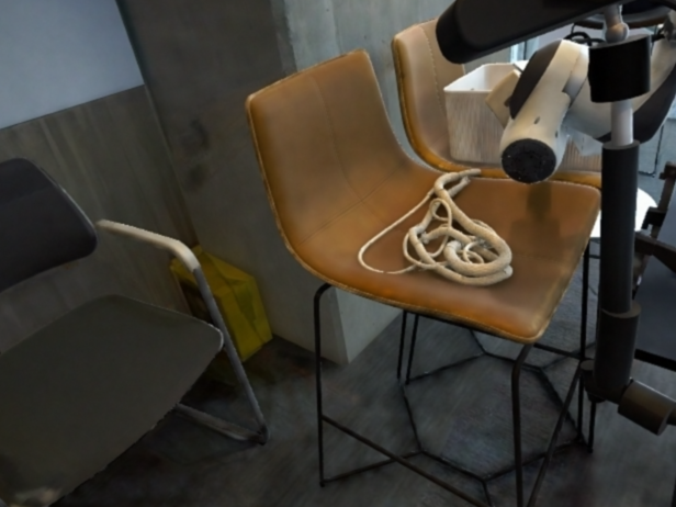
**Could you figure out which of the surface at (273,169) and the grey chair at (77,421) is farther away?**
The grey chair at (77,421)

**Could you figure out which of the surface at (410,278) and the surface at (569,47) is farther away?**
The surface at (410,278)

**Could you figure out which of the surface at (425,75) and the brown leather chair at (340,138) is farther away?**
The surface at (425,75)

